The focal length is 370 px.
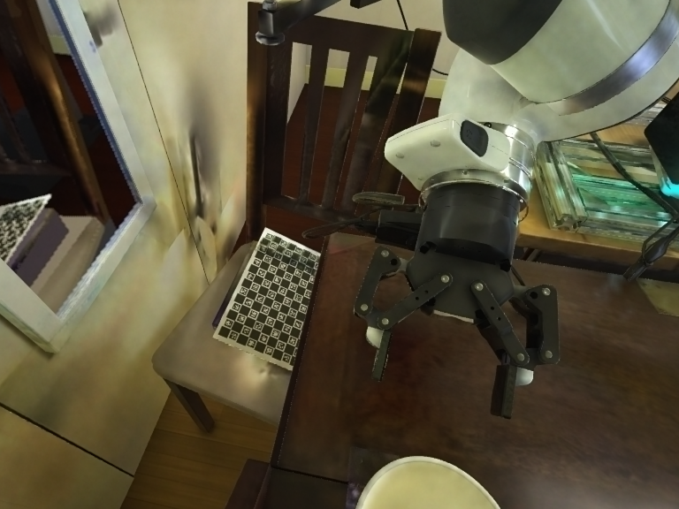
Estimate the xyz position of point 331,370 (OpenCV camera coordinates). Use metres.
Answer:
(-0.010, 0.120, 0.378)

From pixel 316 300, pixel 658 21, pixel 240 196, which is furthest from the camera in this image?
pixel 240 196

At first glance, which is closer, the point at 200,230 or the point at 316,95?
the point at 316,95

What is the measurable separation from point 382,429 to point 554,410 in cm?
17.4

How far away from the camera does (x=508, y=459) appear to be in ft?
1.097

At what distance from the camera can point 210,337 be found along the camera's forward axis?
0.741 m

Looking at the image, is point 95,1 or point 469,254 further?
point 95,1

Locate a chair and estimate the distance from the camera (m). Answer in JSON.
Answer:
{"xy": [224, 370], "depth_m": 0.698}

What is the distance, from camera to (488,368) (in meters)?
0.403

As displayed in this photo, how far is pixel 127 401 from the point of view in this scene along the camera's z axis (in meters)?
0.866

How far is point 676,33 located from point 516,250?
3.878ft

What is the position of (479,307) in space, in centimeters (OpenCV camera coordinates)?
(10.7, 4.1, 29.2)

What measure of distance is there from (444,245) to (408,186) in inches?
64.66

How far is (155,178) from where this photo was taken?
0.837 m

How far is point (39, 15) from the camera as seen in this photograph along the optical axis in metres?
0.464

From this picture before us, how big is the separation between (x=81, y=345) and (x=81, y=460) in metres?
0.262

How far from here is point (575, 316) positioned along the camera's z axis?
0.474 m

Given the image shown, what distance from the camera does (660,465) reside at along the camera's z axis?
348 mm

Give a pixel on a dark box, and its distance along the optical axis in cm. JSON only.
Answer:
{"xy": [221, 309], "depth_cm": 71.6}
